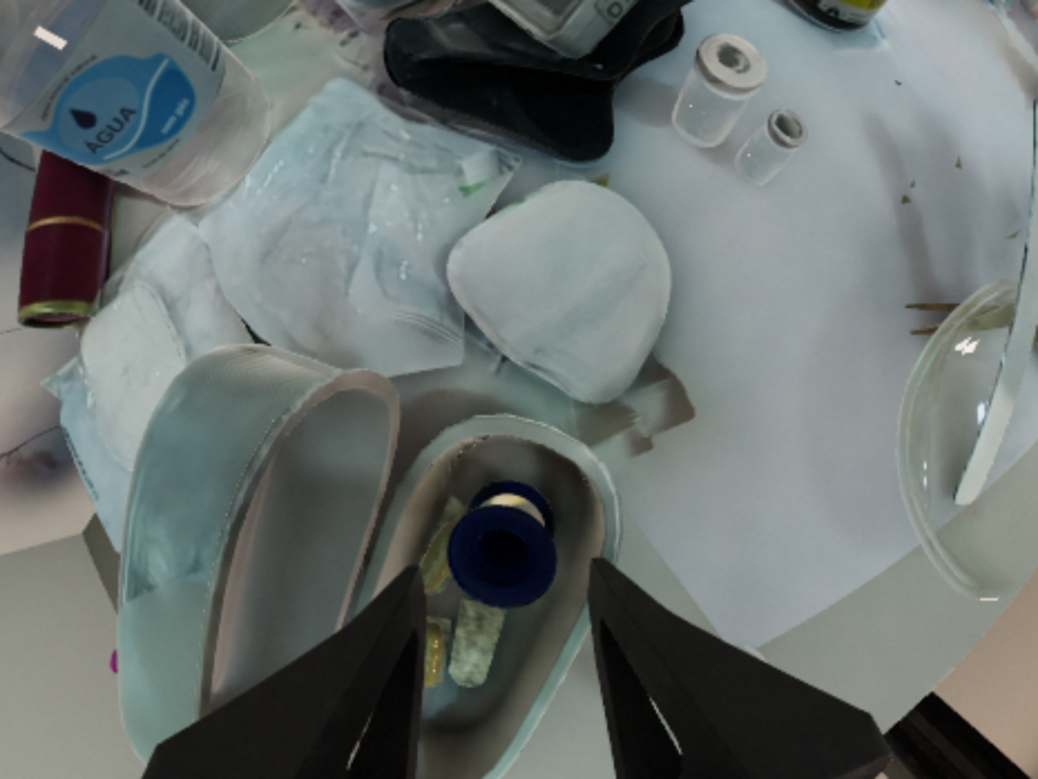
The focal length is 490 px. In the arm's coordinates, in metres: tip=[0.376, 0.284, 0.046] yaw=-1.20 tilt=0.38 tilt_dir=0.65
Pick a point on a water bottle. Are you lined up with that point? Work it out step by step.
Water bottle: pixel (85, 50)
Going straight down, the gripper lands at: (521, 522)
Gap right in the image ≈ -0.104 m
Gap up in the image ≈ 0.144 m
Image right, in the arm's axes = (cos(yaw), sin(yaw)) = (cos(-1.20), sin(-1.20)) = (0.362, -0.932)
Image up, in the arm's axes = (-sin(yaw), cos(yaw)) = (0.932, 0.362)
Move = gap right × image right + gap up × image up = -0.104 × (0.362, -0.932) + 0.144 × (0.932, 0.362) = (0.097, 0.149) m
New position = tip + move = (0.376, 0.284) + (0.097, 0.149) = (0.473, 0.433) m
Distance to move = √(0.097² + 0.149²) = 0.178 m
Lined up (within 0.02 m)? 0.178 ≥ 0.02, so no
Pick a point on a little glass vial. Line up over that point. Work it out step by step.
Little glass vial: pixel (766, 164)
Going straight down, the gripper lands at: (521, 522)
Gap right in the image ≈ 0.092 m
Gap up in the image ≈ 0.121 m
Image right, in the arm's axes = (cos(yaw), sin(yaw)) = (cos(-1.20), sin(-1.20)) = (0.362, -0.932)
Image up, in the arm's axes = (-sin(yaw), cos(yaw)) = (0.932, 0.362)
Move = gap right × image right + gap up × image up = 0.092 × (0.362, -0.932) + 0.121 × (0.932, 0.362) = (0.146, -0.042) m
New position = tip + move = (0.376, 0.284) + (0.146, -0.042) = (0.522, 0.242) m
Distance to move = √(0.146² + (-0.042)²) = 0.152 m
Lined up already (within 0.02 m)? 0.152 ≥ 0.02, so no
